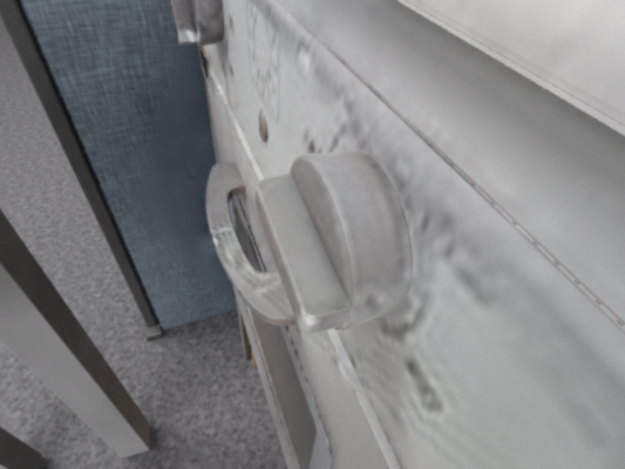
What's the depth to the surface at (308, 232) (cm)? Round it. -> 9 cm
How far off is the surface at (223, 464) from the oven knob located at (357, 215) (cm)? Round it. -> 61 cm
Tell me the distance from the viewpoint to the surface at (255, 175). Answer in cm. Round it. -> 20 cm
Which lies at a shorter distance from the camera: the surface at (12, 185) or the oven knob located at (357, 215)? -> The oven knob located at (357, 215)
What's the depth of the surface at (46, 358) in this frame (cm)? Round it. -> 34 cm
